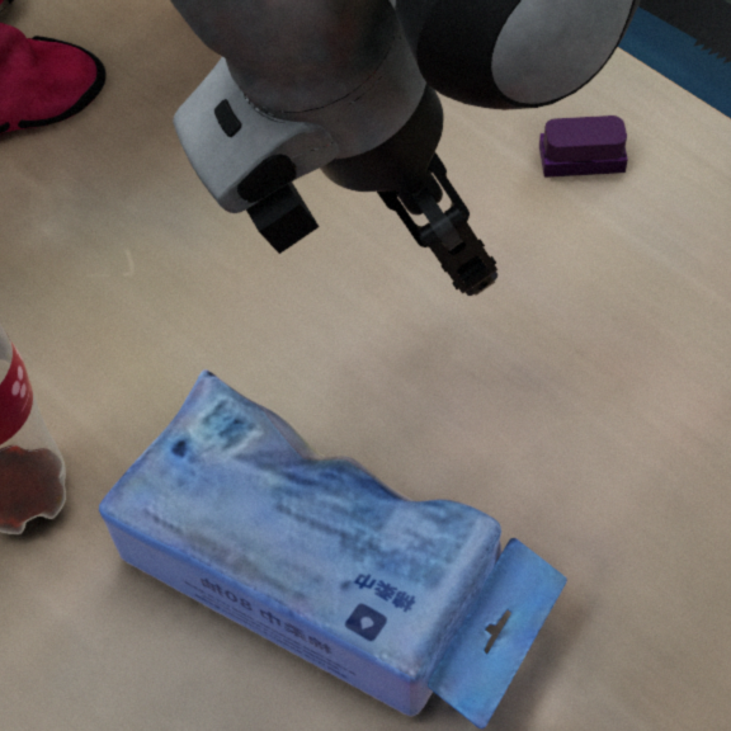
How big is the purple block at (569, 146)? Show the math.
Real span ≈ 6.5 cm
Edge pixels: (539, 148), (625, 143)
Apparent span = √((625 − 539)² + (148 − 143)²) = 86 px
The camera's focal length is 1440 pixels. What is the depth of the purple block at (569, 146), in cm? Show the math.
Distance = focal length × real span / apparent span = 1440 × 6.5 / 86 = 108.8 cm
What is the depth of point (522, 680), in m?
0.867
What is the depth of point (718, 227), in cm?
106.4
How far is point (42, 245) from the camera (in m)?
1.034
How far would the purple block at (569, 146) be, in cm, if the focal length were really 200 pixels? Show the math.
Distance = focal length × real span / apparent span = 200 × 6.5 / 86 = 15.1 cm
